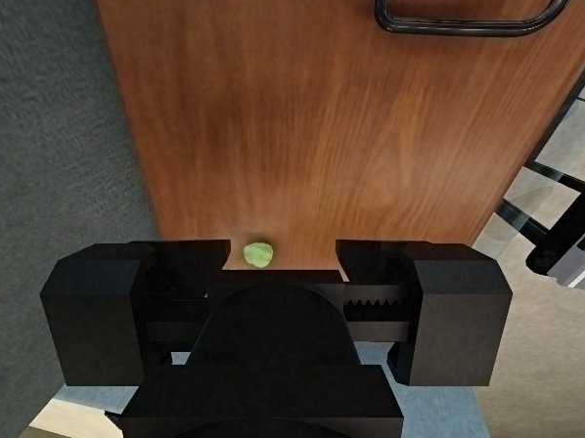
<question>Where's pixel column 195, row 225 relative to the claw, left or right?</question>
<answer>Left.</answer>
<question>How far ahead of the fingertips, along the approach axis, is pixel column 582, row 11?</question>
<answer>6 mm.</answer>
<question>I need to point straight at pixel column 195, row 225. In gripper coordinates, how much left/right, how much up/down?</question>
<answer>Left 123 mm, then down 21 mm.</answer>
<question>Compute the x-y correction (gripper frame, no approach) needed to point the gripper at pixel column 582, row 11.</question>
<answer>Right 204 mm, then up 166 mm.</answer>
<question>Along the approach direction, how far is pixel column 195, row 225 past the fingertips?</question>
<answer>118 mm.</answer>
